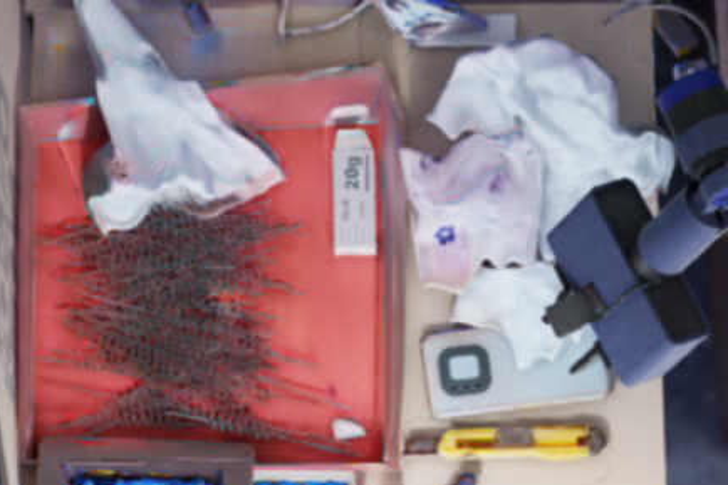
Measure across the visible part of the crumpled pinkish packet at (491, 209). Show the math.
True size ≈ 11.7 cm
Opposite edges: (411, 224), (538, 201)
Size in pixels = √((538 - 411)² + (224 - 201)²) = 129 px
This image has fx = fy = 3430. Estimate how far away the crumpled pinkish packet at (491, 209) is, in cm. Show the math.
Distance from the camera = focal length · true size / size in pixels = 3430 · 11.7 / 129 = 311.1 cm
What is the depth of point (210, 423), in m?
3.106
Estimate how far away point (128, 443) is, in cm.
307.0
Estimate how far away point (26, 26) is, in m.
3.299
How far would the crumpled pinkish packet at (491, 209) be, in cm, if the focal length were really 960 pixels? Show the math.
Distance from the camera = focal length · true size / size in pixels = 960 · 11.7 / 129 = 87.1 cm
